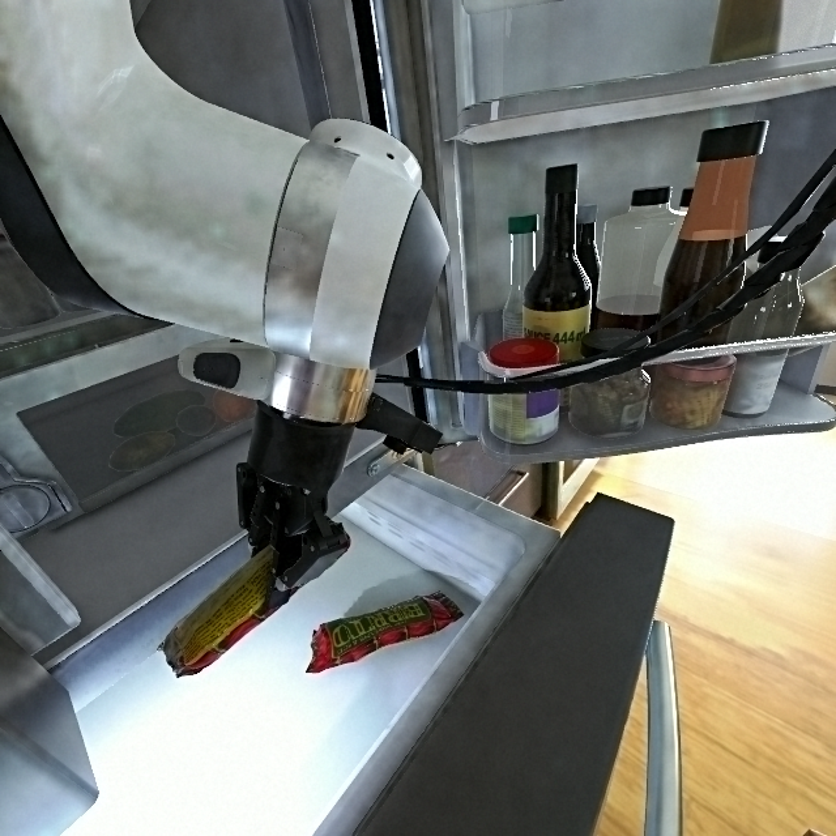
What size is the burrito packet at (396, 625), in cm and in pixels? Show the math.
Actual size ≈ 17.5 cm
Opposite edges: (312, 650), (459, 607)
Size in pixels = √((459 - 312)² + (650 - 607)²) = 153 px
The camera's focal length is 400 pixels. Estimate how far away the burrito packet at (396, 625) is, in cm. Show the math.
Depth = focal length × actual size / size in pixels = 400 × 17.5 / 153 = 45.8 cm
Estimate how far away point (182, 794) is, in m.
0.392
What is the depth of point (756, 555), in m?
1.284
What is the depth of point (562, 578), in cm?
36.7
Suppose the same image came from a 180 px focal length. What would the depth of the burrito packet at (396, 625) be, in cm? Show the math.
Depth = focal length × actual size / size in pixels = 180 × 17.5 / 153 = 20.6 cm
